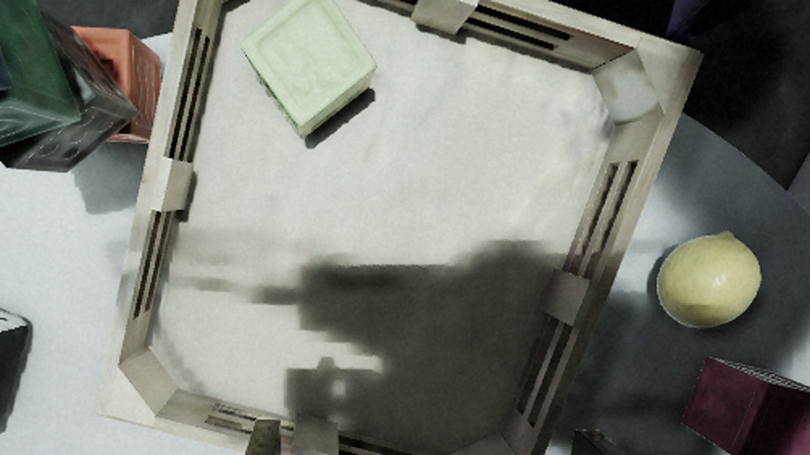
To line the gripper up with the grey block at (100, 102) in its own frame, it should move 131 mm to the left and 116 mm up.
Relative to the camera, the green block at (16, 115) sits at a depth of 193 mm.
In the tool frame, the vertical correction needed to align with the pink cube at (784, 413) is 58 mm down.
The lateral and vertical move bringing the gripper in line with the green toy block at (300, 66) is 43 mm to the left and 141 mm up.
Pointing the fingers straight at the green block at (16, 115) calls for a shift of 146 mm to the left and 104 mm up.
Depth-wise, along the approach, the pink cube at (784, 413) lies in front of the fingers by 142 mm.
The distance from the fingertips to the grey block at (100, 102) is 199 mm.
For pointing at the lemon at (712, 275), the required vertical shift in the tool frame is up.
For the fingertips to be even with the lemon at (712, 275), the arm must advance 147 mm.
